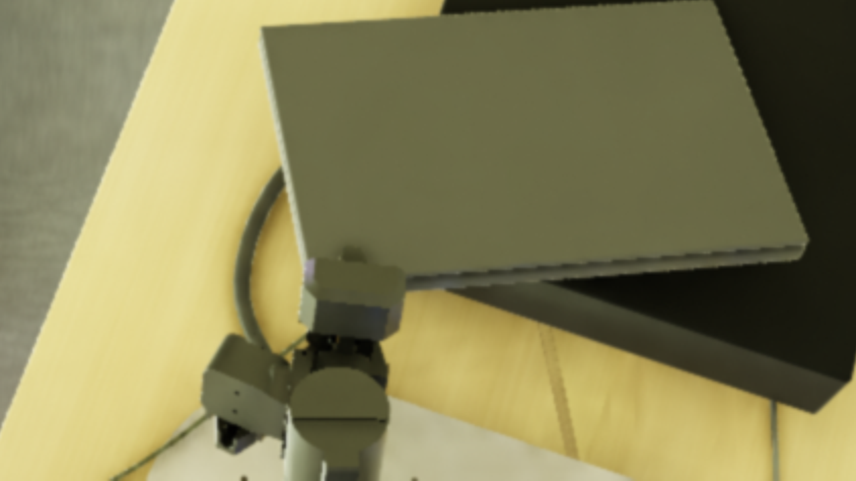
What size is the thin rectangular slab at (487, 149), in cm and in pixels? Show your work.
Physical size: about 34.2 cm
Edge pixels: (282, 162), (766, 132)
Size in pixels = sqrt((766 - 282)^2 + (162 - 132)^2) = 485 px
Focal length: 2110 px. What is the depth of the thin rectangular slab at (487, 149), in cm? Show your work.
Depth = focal length * physical size / size in pixels = 2110 * 34.2 / 485 = 148.8 cm
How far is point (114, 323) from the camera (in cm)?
154.1
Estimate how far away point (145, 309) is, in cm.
154.7
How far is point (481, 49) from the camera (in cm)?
150.9
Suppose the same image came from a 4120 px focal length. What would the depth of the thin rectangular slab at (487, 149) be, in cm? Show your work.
Depth = focal length * physical size / size in pixels = 4120 * 34.2 / 485 = 290.5 cm
